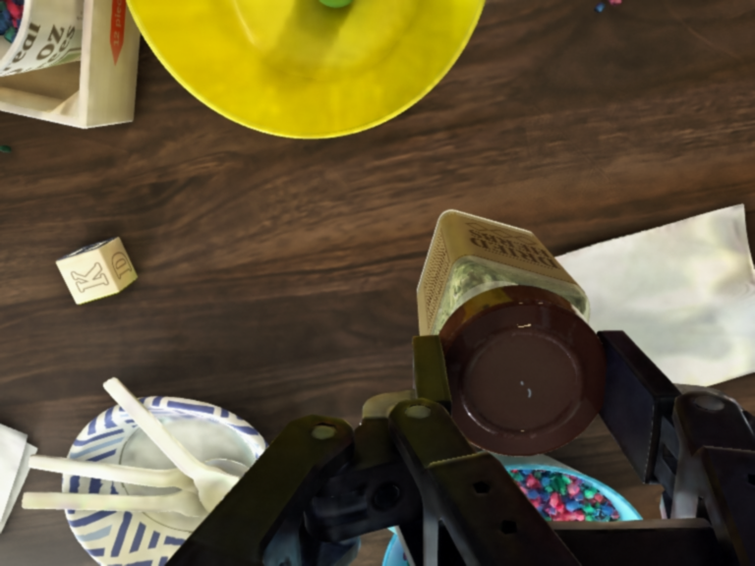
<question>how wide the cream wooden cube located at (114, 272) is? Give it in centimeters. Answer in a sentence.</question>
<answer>A grasp on the cream wooden cube located at (114, 272) requires a jaw opening of about 4.0 cm.</answer>
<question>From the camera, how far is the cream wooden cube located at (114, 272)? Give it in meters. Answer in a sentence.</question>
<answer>In camera coordinates, the cream wooden cube located at (114, 272) has a depth of 0.373 m.</answer>
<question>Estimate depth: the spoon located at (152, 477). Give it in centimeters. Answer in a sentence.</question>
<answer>Along the camera's viewing axis, the spoon located at (152, 477) is 41.1 cm out.</answer>
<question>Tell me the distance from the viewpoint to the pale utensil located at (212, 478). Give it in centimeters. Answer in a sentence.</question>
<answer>The z-distance from the camera to the pale utensil located at (212, 478) is 42.4 cm.</answer>
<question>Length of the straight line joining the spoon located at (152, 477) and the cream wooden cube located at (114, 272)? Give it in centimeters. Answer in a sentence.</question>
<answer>Taking depth into account, the spoon located at (152, 477) and the cream wooden cube located at (114, 272) are 14.2 cm apart.</answer>
